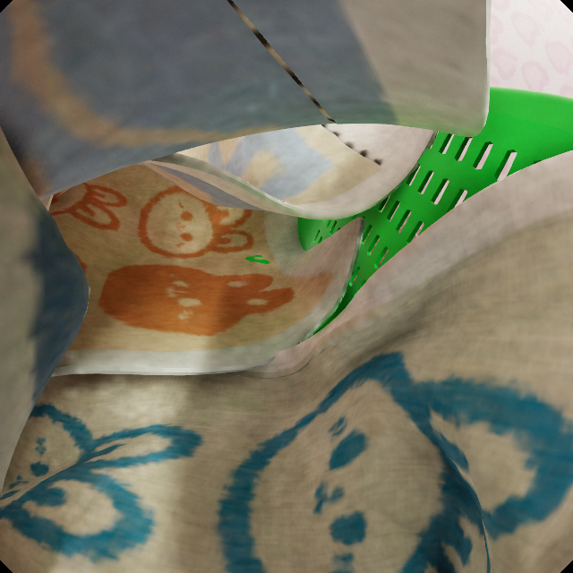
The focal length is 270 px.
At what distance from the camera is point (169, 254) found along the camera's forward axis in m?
0.116

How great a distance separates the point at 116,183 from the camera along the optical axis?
12.0cm

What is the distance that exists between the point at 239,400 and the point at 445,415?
0.046 meters

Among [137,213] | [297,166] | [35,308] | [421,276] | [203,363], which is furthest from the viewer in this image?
[137,213]

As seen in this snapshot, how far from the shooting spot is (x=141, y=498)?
0.027 meters

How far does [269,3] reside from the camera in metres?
0.016

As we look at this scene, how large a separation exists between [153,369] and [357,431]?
41 mm

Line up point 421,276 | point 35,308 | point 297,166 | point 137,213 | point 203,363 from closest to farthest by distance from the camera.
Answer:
point 35,308 → point 421,276 → point 203,363 → point 297,166 → point 137,213

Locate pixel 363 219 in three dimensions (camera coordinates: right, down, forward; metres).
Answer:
(0.025, -0.022, 0.085)

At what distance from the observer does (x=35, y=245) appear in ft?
0.049

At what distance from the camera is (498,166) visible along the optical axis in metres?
0.036

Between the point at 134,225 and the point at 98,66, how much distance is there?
11.0 centimetres

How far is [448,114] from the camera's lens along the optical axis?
0.027 m

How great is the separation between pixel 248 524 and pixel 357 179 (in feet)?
0.277

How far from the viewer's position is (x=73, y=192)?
0.304 feet

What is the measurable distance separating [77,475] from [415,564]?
0.053 metres

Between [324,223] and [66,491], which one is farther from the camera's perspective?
[324,223]

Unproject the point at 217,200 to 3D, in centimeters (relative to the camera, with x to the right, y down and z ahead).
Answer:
(-2.0, -2.5, 7.4)

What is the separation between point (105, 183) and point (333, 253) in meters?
0.122

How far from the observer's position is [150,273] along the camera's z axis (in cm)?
9.7

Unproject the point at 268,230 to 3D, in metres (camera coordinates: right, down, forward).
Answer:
(-0.010, -0.031, 0.151)

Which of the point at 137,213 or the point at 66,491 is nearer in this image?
the point at 66,491

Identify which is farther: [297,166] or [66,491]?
[297,166]
